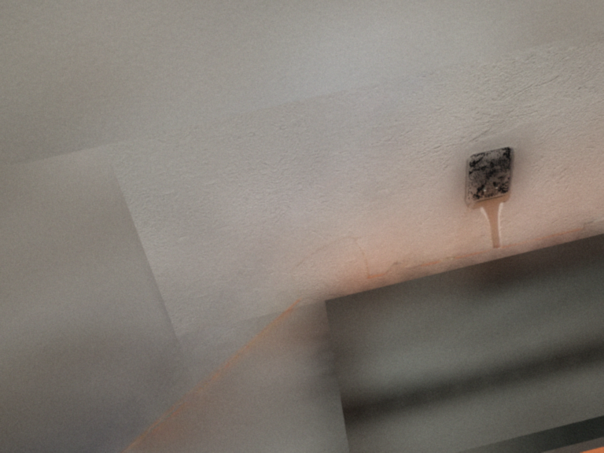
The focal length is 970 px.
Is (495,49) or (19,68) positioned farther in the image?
(495,49)

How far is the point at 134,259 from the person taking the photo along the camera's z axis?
1.486m

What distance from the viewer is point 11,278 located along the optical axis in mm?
1460

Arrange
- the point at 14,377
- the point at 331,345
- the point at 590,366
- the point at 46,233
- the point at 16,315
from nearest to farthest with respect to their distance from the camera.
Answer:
the point at 46,233 → the point at 16,315 → the point at 14,377 → the point at 331,345 → the point at 590,366

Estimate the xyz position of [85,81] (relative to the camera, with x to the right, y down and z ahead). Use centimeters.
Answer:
(-27.3, -18.3, 122.1)

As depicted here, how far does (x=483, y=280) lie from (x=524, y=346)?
0.882ft

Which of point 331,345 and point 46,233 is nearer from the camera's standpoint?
point 46,233

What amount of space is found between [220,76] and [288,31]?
10.8 cm

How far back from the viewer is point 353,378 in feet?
6.138

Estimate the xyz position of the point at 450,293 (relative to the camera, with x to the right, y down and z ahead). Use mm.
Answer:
(264, 120, 1729)

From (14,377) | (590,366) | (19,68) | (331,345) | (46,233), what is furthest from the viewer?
(590,366)

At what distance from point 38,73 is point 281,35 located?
12.08 inches

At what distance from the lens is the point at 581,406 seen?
215.4cm

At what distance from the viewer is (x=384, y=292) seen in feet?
5.524

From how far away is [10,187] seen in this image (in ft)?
4.350

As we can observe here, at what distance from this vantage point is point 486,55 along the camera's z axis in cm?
132.9

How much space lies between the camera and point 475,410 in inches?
81.30

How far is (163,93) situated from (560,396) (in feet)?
4.075

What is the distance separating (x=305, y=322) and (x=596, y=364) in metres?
0.703

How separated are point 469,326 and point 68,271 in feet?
2.498

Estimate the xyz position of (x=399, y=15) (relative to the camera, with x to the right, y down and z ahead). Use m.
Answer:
(0.125, -0.271, 1.247)

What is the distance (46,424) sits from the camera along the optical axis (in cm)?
176.6

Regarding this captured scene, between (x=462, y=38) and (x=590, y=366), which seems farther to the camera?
(x=590, y=366)
